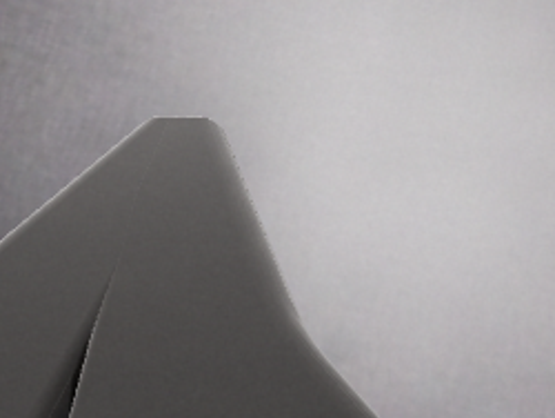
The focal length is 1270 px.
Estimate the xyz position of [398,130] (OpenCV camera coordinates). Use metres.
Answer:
(0.010, -0.007, 0.110)

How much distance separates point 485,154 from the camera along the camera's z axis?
0.11 metres

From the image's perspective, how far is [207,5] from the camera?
0.373 ft

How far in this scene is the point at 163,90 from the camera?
111mm

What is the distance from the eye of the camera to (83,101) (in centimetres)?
11.1

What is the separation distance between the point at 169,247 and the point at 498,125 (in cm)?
6.1

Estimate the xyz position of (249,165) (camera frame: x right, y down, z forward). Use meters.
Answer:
(-0.002, -0.004, 0.109)

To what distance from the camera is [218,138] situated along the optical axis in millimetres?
72

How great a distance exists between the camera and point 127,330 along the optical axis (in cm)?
4.5

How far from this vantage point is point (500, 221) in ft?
0.35

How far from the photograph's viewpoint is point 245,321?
0.151 feet

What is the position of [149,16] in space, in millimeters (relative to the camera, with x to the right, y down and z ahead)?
(-11, -17, 113)

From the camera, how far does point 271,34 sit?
11.3cm

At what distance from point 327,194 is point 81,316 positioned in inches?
2.45
